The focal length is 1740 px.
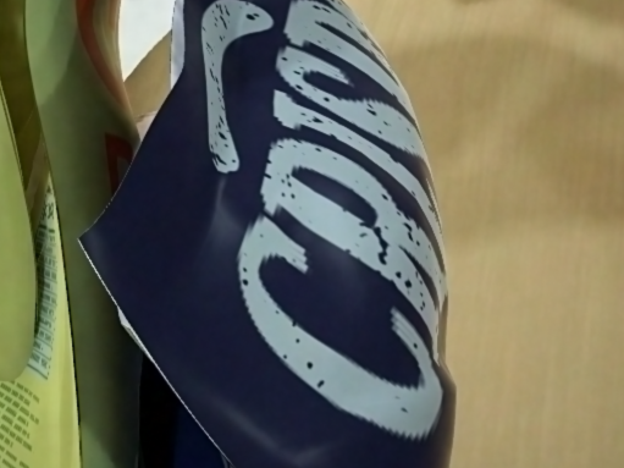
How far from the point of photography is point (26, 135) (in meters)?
0.593

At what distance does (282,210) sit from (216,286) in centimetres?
2.8

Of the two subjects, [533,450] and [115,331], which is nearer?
[115,331]

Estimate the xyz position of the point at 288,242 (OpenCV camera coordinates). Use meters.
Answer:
(-0.005, 0.002, 0.398)

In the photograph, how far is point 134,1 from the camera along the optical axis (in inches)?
34.15

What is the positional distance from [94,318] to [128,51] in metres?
0.380

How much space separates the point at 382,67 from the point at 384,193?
0.198 feet

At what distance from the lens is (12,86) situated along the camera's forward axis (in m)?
0.602

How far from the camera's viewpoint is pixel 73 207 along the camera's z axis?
46.0cm

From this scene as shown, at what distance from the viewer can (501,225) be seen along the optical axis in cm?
76.4

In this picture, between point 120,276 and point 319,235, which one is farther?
point 319,235

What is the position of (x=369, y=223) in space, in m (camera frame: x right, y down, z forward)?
(0.014, -0.003, 0.412)

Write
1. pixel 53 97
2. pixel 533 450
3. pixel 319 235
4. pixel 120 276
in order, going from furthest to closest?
pixel 533 450
pixel 53 97
pixel 319 235
pixel 120 276

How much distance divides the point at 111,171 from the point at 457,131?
35.3 centimetres

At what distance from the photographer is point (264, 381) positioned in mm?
382

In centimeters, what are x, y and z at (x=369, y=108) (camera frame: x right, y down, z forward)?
(1.5, -3.2, 44.8)

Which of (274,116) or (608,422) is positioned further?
(608,422)

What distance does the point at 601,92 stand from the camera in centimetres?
83.0

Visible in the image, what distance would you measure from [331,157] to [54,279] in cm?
14.1

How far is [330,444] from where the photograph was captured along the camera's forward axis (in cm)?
38.3

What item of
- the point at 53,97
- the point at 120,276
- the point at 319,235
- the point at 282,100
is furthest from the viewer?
the point at 53,97

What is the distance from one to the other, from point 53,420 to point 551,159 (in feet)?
1.220

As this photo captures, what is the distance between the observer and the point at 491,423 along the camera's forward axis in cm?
68.3
